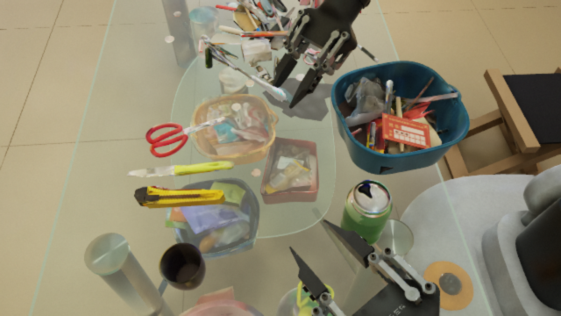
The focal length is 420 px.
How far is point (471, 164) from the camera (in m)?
1.28
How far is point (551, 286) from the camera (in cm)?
66.9
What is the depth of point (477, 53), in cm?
158.1
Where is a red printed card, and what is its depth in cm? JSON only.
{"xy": [391, 131], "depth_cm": 70.5}
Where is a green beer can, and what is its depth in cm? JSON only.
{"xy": [363, 207], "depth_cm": 57.4}
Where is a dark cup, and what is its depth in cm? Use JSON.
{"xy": [183, 270], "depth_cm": 63.2}
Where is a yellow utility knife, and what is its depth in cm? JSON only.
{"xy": [176, 196], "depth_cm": 69.8}
